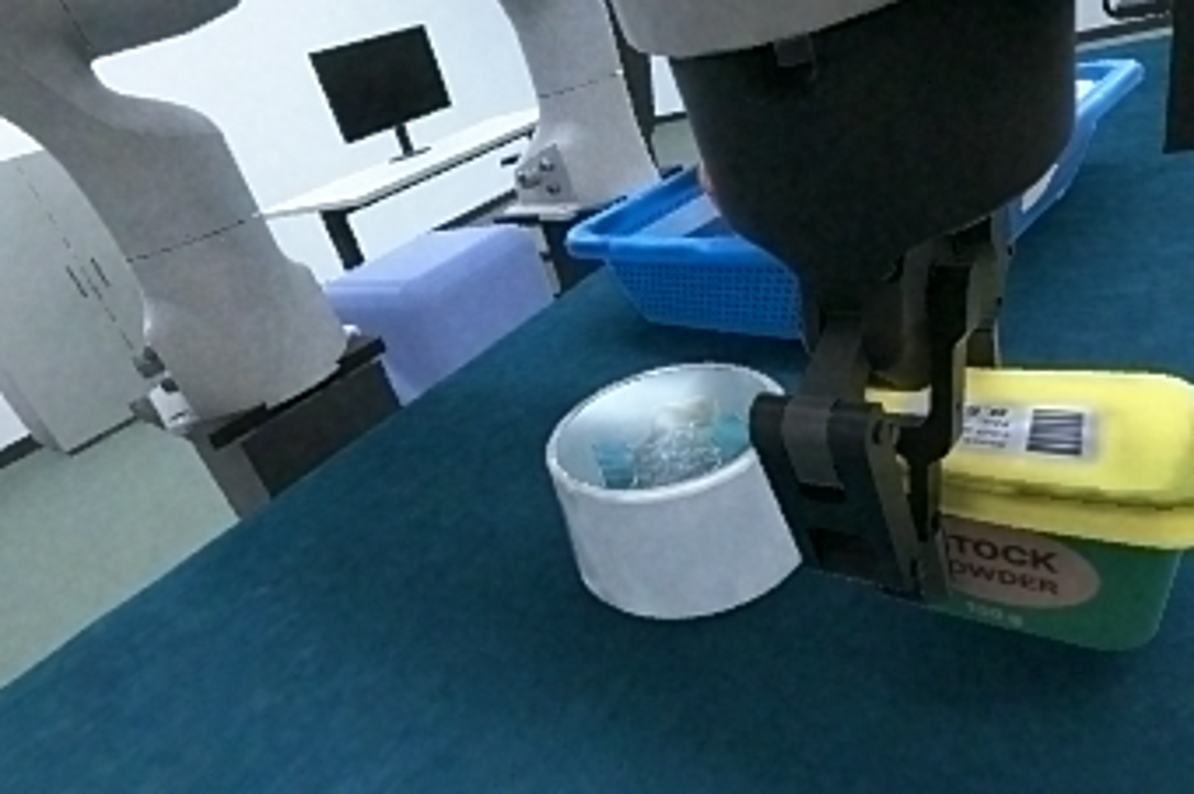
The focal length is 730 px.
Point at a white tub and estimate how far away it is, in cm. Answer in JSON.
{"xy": [702, 529], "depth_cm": 26.1}
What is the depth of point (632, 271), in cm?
50.3
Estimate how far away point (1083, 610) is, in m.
0.193
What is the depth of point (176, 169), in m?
0.538
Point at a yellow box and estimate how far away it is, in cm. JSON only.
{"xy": [1083, 543], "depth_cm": 18.2}
